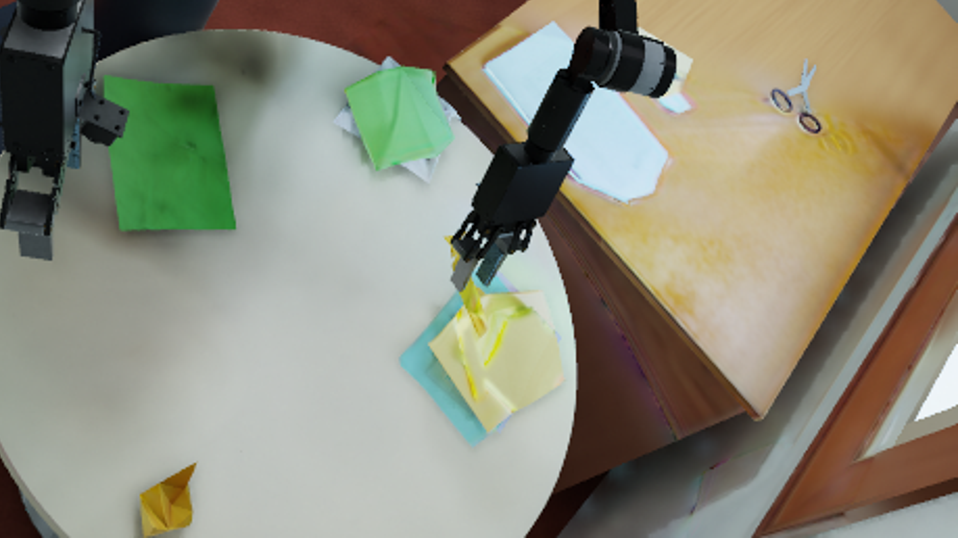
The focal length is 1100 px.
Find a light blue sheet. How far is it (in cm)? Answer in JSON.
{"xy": [437, 376], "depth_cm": 142.7}
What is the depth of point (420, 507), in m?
1.338
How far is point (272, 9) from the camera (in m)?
2.546
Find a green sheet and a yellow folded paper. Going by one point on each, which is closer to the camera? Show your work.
Green sheet: pixel (153, 169), depth: about 137.3 cm
Yellow folded paper: pixel (168, 495), depth: about 118.9 cm
Depths: 118.9 < 137.3
Answer: yellow folded paper
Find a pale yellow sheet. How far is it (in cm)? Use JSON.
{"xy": [522, 365], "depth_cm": 149.3}
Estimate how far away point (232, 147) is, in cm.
144.4
